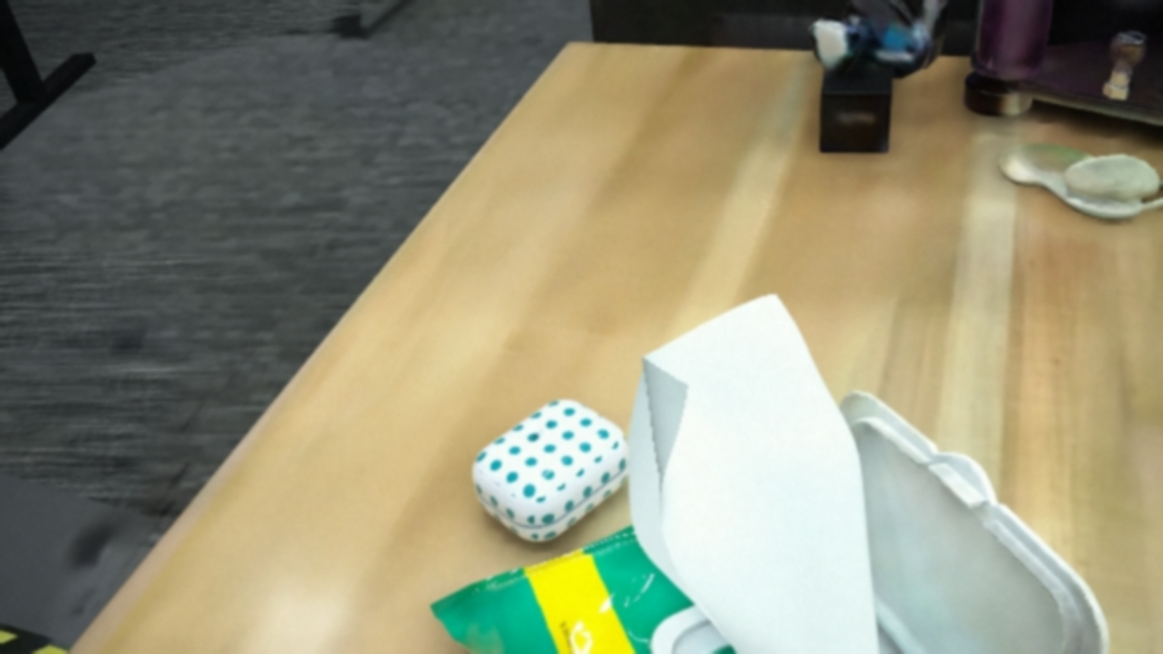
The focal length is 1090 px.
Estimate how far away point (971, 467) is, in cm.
27.7
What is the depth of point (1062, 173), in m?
0.616
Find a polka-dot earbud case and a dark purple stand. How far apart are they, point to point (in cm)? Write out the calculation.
Polka-dot earbud case: pixel (542, 495), depth ≈ 42.6 cm
Dark purple stand: pixel (1100, 71), depth ≈ 66.6 cm
Difference in the image plane ≈ 40.1 cm
Depth difference = 66.6 − 42.6 = 24.0 cm
Total distance = √(difference in the image plane² + depth difference²) = √(40.1² + 24.0²) = 46.7 cm
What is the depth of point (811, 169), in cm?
65.8
